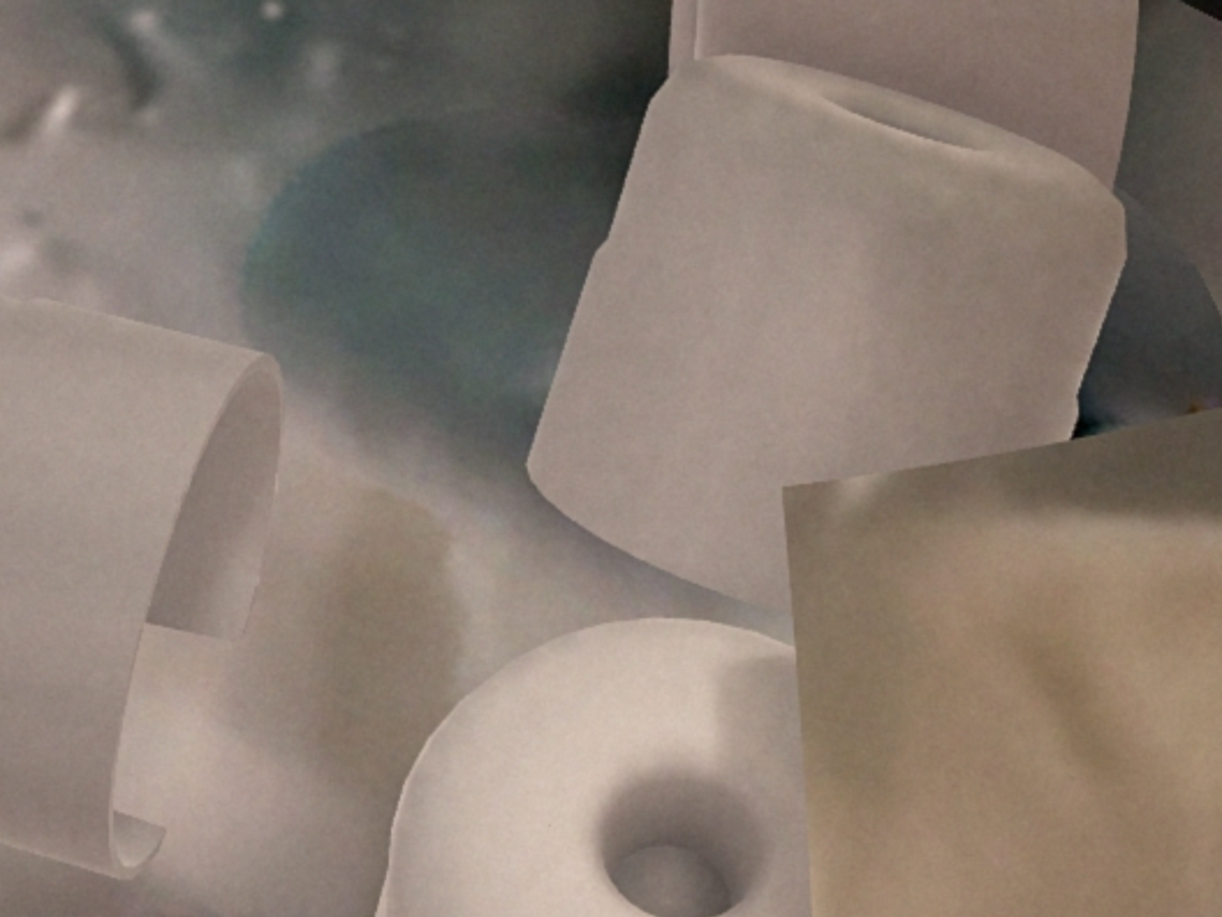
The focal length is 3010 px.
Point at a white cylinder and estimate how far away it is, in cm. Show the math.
Position in the image: (774, 232)
Edges: (590, 269), (1073, 430)
Span in pixels = √((1073 - 590)² + (430 - 269)²) = 509 px
Physical span ≈ 5.8 cm
Depth = focal length × physical span / span in pixels = 3010 × 5.8 / 509 = 34.3 cm
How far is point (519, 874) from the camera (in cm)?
29.3
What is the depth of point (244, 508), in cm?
36.3
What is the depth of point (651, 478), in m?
0.34
